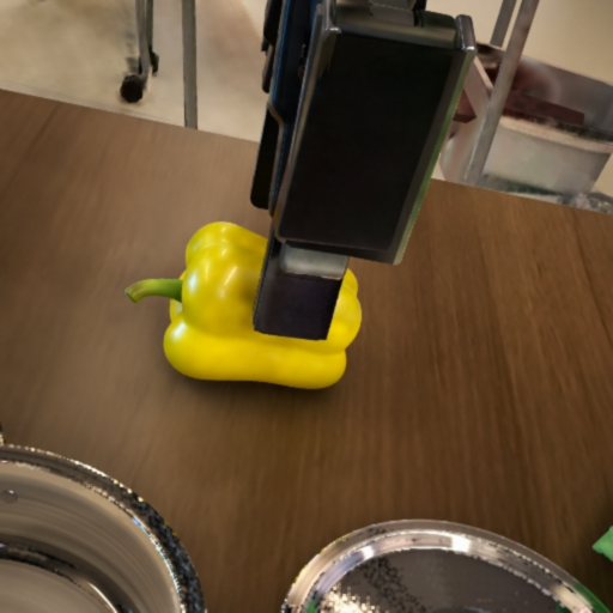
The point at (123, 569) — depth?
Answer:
23.2 centimetres
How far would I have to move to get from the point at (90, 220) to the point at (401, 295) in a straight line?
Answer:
12.4 centimetres
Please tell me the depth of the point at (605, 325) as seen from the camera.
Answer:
39.5 centimetres
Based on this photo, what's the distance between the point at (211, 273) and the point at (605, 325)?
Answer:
18.3 centimetres
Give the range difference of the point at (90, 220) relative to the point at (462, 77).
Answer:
17.8 centimetres
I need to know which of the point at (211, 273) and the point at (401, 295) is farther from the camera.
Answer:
The point at (401, 295)
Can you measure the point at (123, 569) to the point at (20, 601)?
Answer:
2.6 centimetres
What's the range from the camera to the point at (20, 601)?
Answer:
23.3 centimetres
